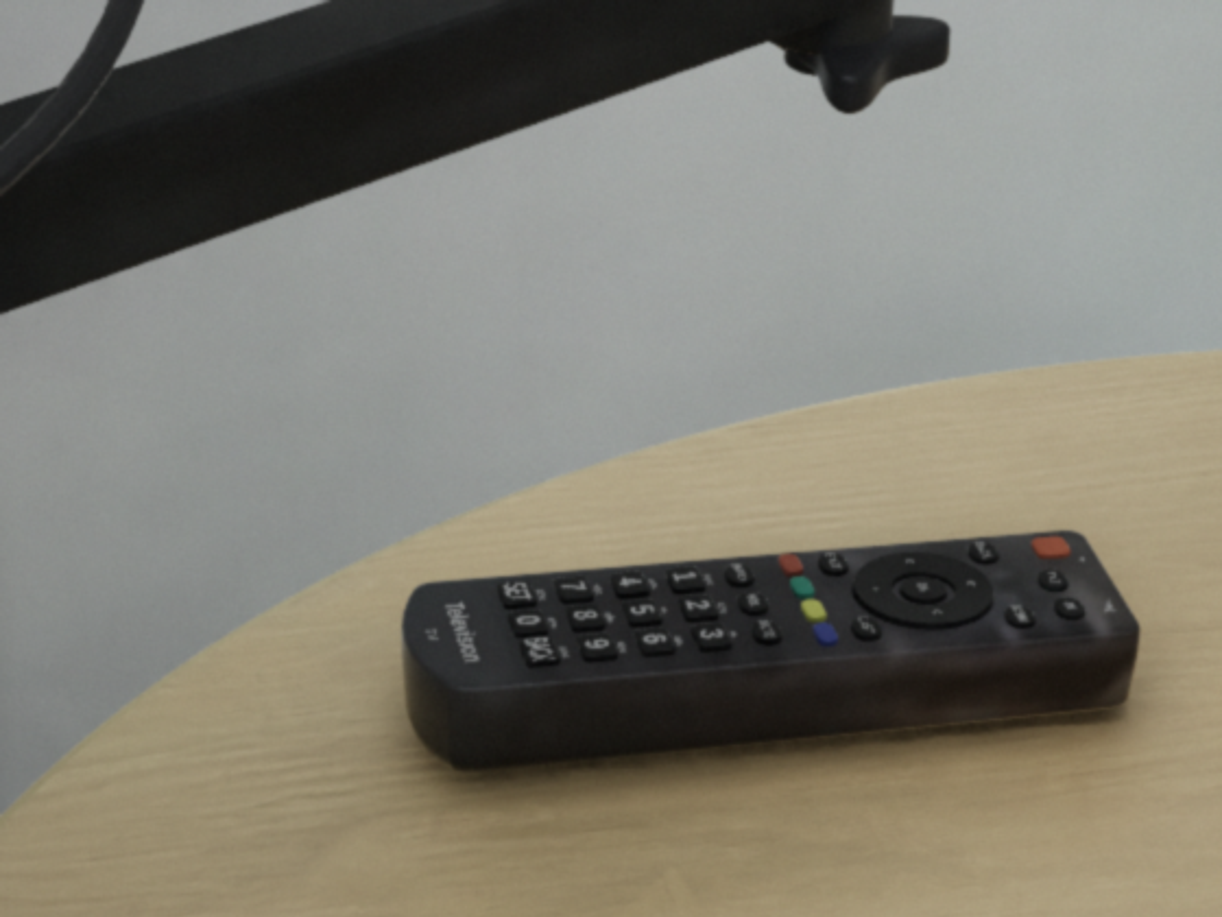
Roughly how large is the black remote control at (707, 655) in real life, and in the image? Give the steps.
True size ~ 16.1 cm
Edge pixels: (403, 681), (1136, 620)
Apparent size = sqrt((1136 - 403)**2 + (681 - 620)**2) = 736 px
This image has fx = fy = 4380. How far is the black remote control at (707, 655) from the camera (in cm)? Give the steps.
Depth = focal length * true size / apparent size = 4380 * 16.1 / 736 = 95.8 cm
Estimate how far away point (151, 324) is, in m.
1.332
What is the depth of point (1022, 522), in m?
1.044
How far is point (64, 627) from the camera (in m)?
1.366
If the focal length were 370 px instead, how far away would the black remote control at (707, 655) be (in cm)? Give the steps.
Depth = focal length * true size / apparent size = 370 * 16.1 / 736 = 8.1 cm
